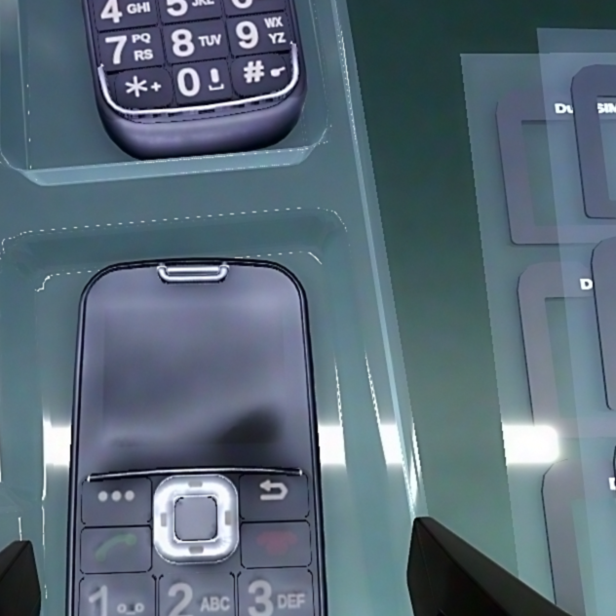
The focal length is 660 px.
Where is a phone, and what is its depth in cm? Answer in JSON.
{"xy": [243, 582], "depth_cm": 13.4}
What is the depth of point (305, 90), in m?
0.161
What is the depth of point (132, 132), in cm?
15.6
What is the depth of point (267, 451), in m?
0.141
